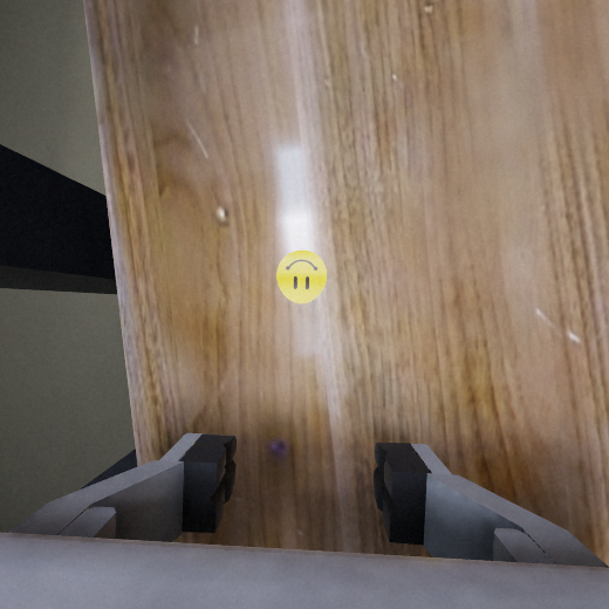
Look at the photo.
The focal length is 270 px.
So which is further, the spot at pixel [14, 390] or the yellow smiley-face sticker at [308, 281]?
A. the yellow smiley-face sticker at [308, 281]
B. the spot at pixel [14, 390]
B
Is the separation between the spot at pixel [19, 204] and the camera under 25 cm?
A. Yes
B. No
B
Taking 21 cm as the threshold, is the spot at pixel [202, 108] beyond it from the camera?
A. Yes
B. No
B
